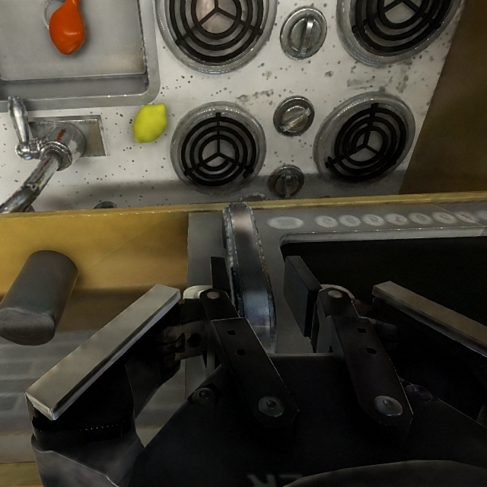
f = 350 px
Query: my fingertips and the faucet at 11,206: how far apart in mm?
Result: roughly 263 mm
Query: Compute the distance along the gripper's forward axis from the finger tips to the dark grey cylinder at 44,291. Answer in mm.
Result: roughly 62 mm
Query: tool tip to the tap lever at 30,150, in tool frame
Answer in mm.
Result: 234 mm to the left, 27 mm up, 287 mm forward
